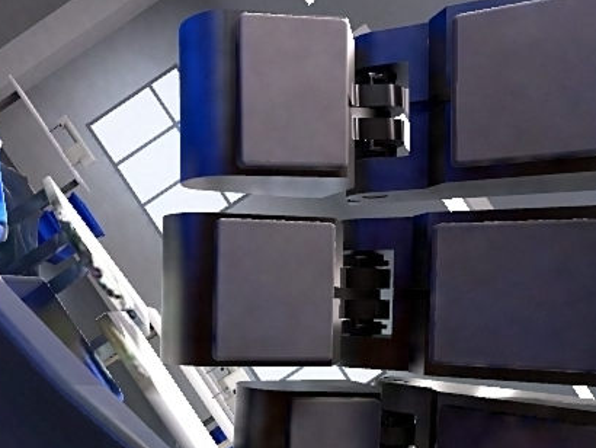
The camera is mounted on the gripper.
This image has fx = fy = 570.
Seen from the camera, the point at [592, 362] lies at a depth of 4.2 inches.
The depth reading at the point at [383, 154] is 4.8 inches.
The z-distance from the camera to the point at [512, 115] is 4.3 inches.
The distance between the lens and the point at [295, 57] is 4.2 inches.
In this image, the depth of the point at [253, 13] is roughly 4.2 inches.
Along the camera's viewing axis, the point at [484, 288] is 4.4 inches out.
